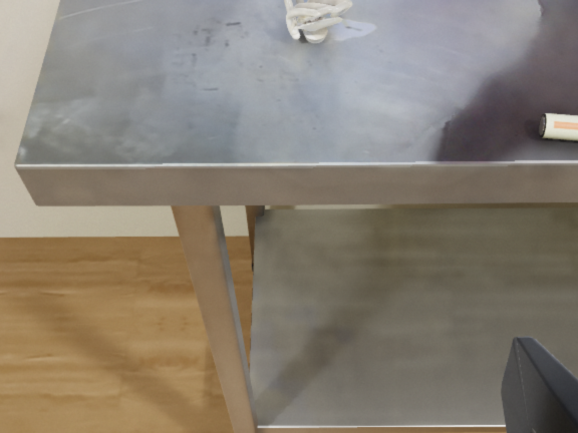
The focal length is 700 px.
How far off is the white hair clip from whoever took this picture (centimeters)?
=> Estimated at 41.6 centimeters.
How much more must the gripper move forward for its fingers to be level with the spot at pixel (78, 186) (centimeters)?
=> Around 25.8 centimeters to go.
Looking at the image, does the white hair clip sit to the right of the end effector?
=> Yes.
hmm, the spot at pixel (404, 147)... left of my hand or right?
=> Right, no doubt.
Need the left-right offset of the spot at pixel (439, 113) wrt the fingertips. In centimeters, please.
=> Roughly 9.5 centimeters to the right.
